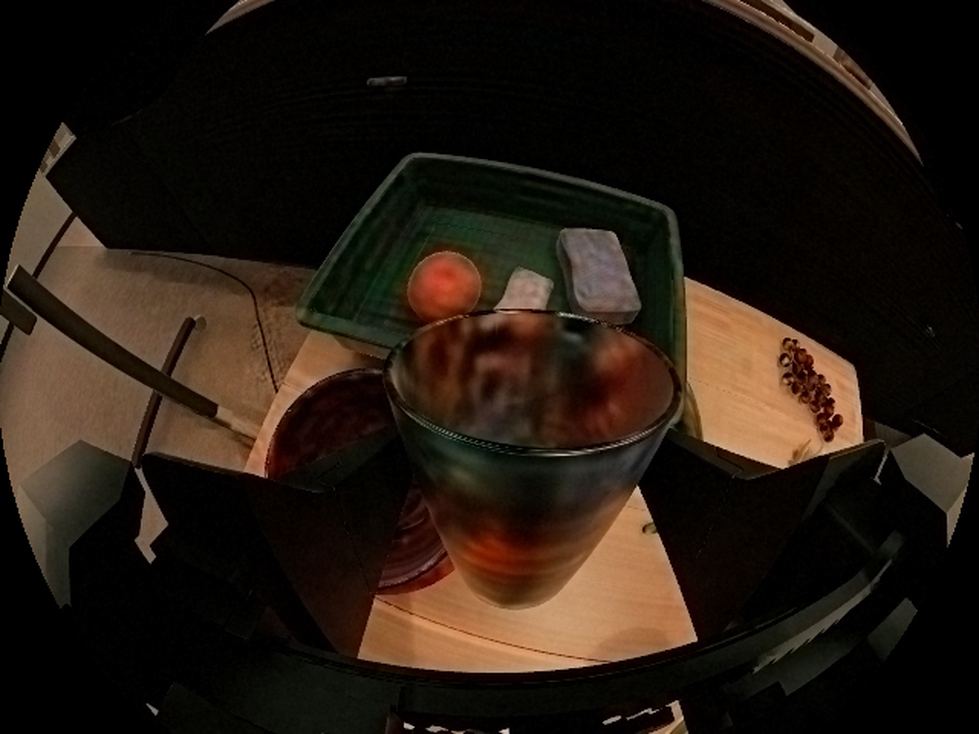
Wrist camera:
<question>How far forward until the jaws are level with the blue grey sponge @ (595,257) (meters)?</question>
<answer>0.260 m.</answer>
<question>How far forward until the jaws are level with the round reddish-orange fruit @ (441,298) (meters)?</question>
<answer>0.186 m.</answer>
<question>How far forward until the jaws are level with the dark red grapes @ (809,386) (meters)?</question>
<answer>0.172 m.</answer>
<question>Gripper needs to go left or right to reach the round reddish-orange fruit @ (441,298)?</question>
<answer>Left.</answer>
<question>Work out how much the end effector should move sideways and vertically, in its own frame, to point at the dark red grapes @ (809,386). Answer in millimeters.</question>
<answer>384 mm right, 57 mm down.</answer>
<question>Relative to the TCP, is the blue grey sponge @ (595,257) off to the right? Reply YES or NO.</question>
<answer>YES.</answer>
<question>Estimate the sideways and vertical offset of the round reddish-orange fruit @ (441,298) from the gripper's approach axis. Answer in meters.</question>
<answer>0.051 m left, 0.022 m up.</answer>
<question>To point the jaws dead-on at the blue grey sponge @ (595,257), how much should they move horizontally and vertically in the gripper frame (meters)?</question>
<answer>0.101 m right, 0.060 m up.</answer>
